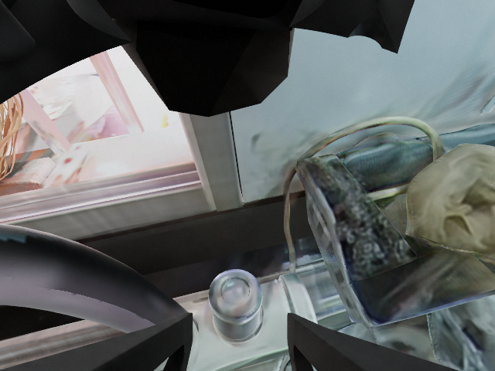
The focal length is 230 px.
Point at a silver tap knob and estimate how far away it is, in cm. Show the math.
Position in the image: (243, 314)
Edge pixels: (209, 304), (261, 304)
Apparent size = 261 - 209 = 52 px
Real size ≈ 3.2 cm
Depth = focal length × real size / apparent size = 230 × 3.2 / 52 = 14.2 cm
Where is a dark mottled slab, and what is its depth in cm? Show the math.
Position in the image: (359, 221)
Edge pixels: (323, 155), (385, 271)
Apparent size = √((385 - 323)² + (271 - 155)²) = 132 px
Real size ≈ 10.0 cm
Depth = focal length × real size / apparent size = 230 × 10.0 / 132 = 17.4 cm
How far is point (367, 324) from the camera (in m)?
0.153
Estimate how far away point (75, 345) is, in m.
0.261
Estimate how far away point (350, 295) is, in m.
0.166
